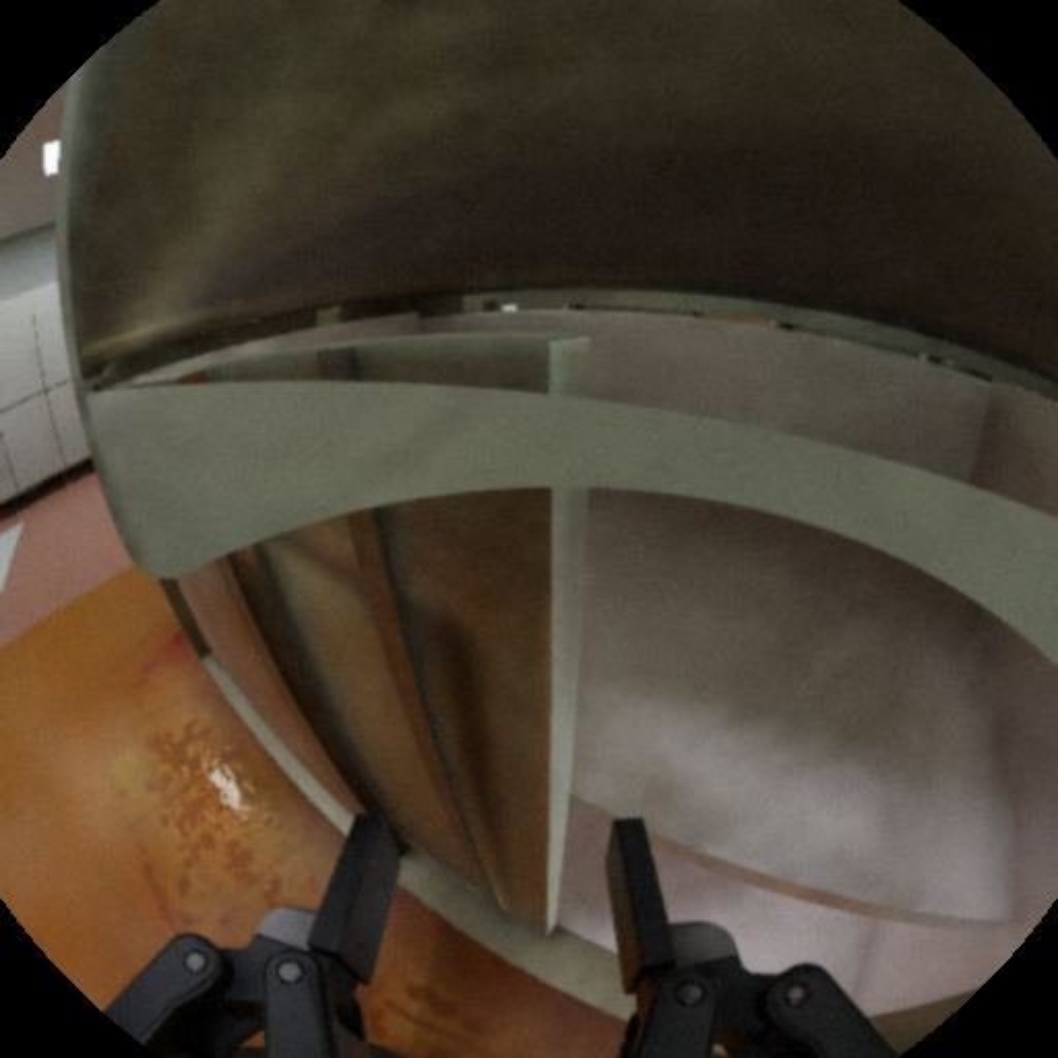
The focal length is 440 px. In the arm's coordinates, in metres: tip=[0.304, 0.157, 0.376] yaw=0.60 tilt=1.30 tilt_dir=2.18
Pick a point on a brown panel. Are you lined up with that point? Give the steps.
Brown panel: at (292, 697)
Going straight down, the gripper lands at: (534, 969)
Gap right in the picture ~ -0.166 m
Gap up in the picture ~ 0.138 m
Picture right, in the arm's axes = (cos(yaw), sin(yaw)) = (cos(0.60), sin(0.60)) = (0.825, 0.565)
Picture up, in the arm's axes = (-sin(yaw), cos(yaw)) = (-0.565, 0.825)
Move = gap right * picture right + gap up * picture up = -0.166 * (0.825, 0.565) + 0.138 * (-0.565, 0.825) = (-0.215, 0.020) m
Target = tip + move = (0.304, 0.157) + (-0.215, 0.020) = (0.089, 0.177) m
Distance to move = sqrt((-0.215)**2 + 0.020**2) = 0.216 m
Lined up (within 0.02 m)? 0.216 >= 0.02, so no
